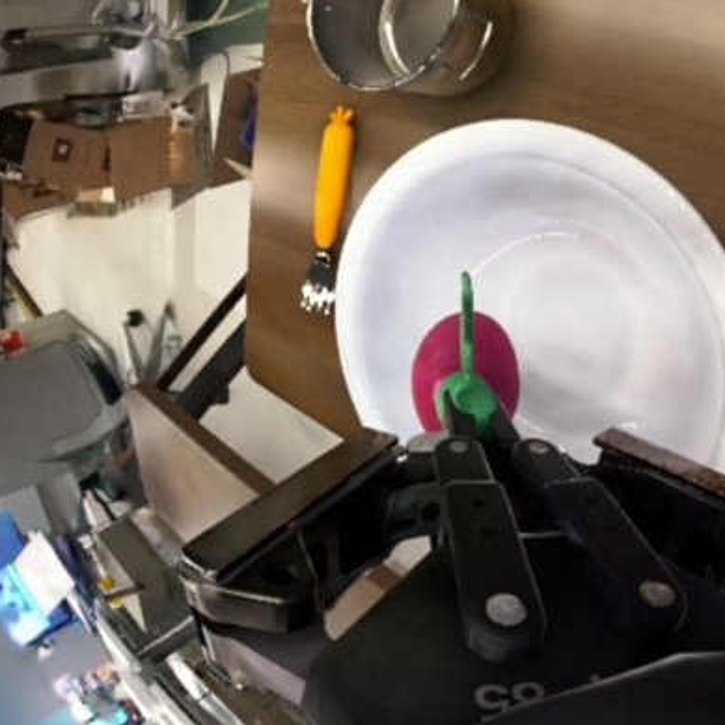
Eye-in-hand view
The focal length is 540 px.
Prompt: What is the distance between the camera and the fork at 332,140? No need to be exact.
Response: ~34 centimeters

Prompt: Estimate the camera's range to the silver metal pot at 427,0. No need to be exact.
Response: ~27 centimeters

Prompt: How far is point 584,60 from where the picture was taken? No need to be exact.
Response: ~23 centimeters

Prompt: Give the depth of point 97,431 relative to the camera. No need to be exact.
Response: ~180 centimeters

Prompt: What's the range from the camera to point 507,599? No need to be exact.
Response: ~7 centimeters

Prompt: What's the depth of point 0,388 in this frame? No need to be exact.
Response: ~157 centimeters

Prompt: Could you check if point 358,101 is closer to the camera than 50 centimeters? True or false?
Response: true

